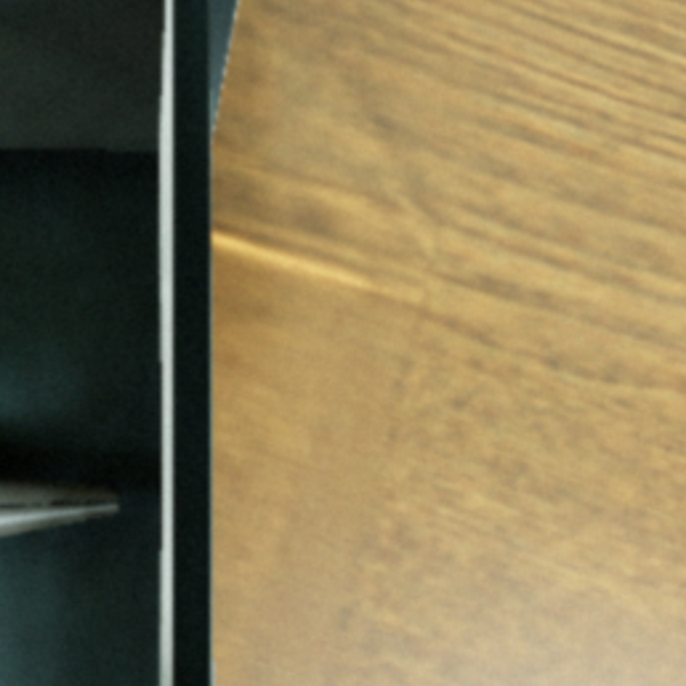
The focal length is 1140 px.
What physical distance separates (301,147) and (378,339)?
3.1cm

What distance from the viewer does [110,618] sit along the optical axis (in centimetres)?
15.6

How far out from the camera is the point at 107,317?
16.1 centimetres

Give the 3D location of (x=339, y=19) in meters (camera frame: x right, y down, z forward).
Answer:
(-0.001, -0.048, 0.177)

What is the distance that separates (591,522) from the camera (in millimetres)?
174

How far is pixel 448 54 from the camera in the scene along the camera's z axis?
179 mm

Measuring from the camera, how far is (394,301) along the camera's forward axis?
17.3cm

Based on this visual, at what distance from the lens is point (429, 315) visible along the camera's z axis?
0.570ft

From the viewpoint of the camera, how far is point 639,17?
184 millimetres

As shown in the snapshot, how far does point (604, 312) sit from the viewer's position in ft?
0.585

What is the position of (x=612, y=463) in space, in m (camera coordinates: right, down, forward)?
(0.040, 0.018, 0.176)

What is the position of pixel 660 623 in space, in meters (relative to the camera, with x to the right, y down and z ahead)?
(0.047, 0.042, 0.174)

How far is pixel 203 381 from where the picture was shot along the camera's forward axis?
0.087 metres
